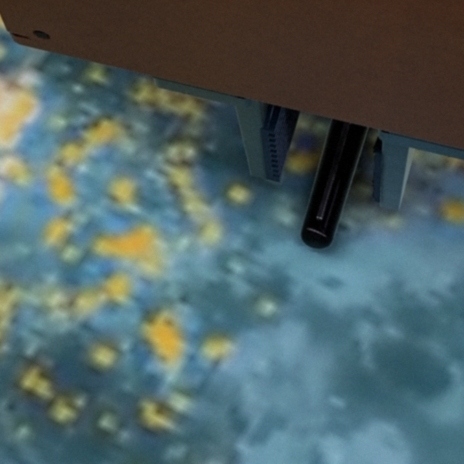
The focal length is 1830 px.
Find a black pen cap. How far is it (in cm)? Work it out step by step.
Position in the image: (351, 145)
Opposite edges: (314, 180), (348, 190)
Size in the image = √((348 − 314)² + (190 − 180)²) = 35 px
True size ≈ 1.1 cm
Distance = focal length × true size / size in the image = 1830 × 1.1 / 35 = 57.5 cm
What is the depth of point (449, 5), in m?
0.383
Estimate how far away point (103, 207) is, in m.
0.554
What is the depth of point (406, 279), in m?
0.545
